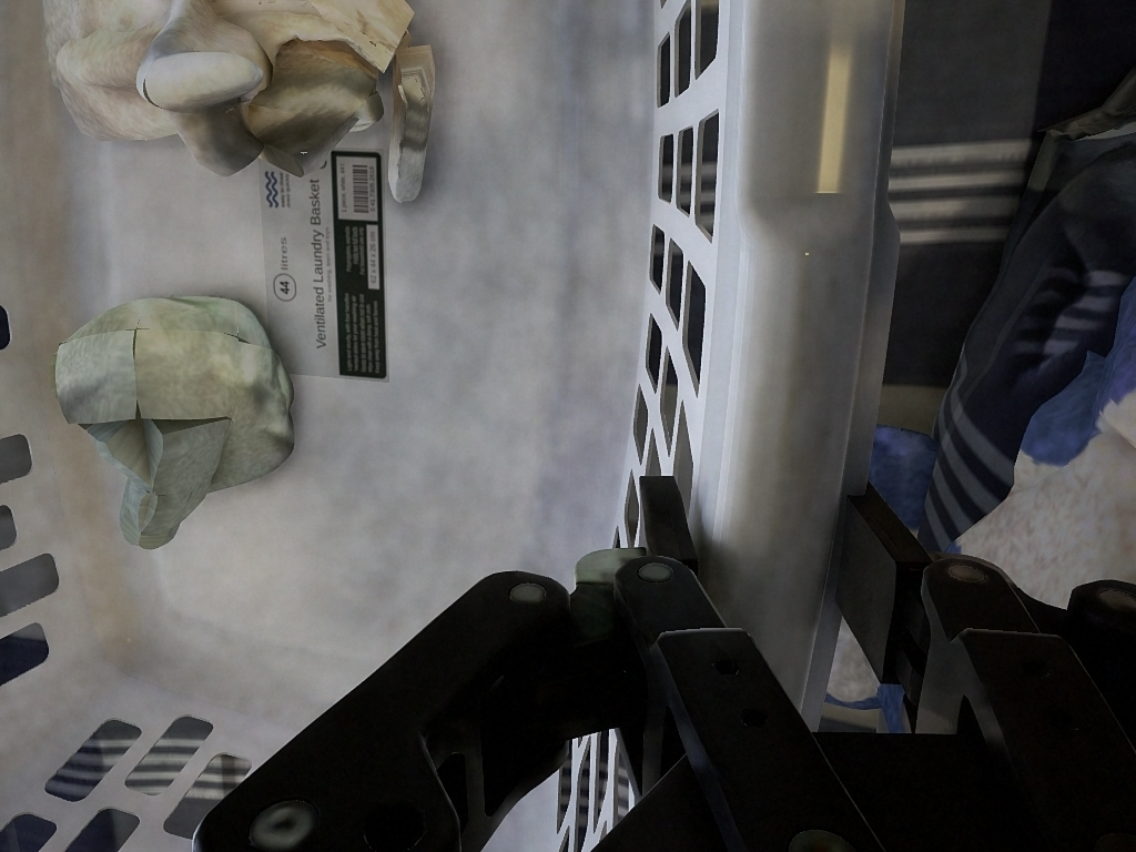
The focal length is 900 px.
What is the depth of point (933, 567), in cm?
12.9
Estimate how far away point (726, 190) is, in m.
0.139
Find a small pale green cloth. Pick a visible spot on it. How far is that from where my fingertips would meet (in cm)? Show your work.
Where the fingertips would meet: at (748, 525), depth ≈ 17.4 cm
Small pale green cloth: at (192, 365), depth ≈ 38.7 cm
Forward = object depth - fingertip depth = 38.7 - 17.4 = 21.3 cm
Right of the fingertips ≈ -19.7 cm
Down from the fingertips ≈ -4.6 cm
Distance = √(forward² + right² + down²) = √(21.3² + (-19.7)² + (-4.6)²) = 29.4 cm
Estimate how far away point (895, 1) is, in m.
0.138
